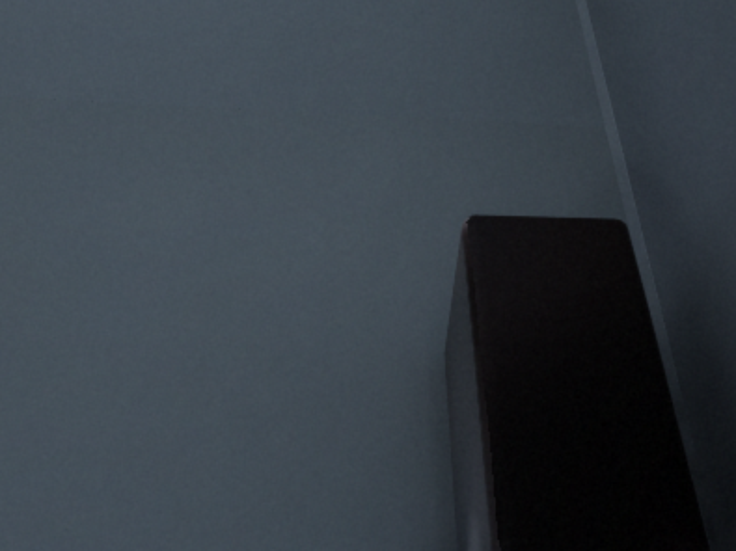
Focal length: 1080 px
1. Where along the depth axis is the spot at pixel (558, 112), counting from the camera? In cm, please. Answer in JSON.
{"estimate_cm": 55.4}
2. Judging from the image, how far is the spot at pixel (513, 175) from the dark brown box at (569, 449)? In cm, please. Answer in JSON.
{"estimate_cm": 22.9}
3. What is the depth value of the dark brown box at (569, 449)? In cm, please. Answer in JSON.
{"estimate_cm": 31.0}
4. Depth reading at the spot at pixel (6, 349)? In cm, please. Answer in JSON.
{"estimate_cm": 42.9}
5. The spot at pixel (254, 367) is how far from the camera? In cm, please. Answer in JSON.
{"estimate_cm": 42.7}
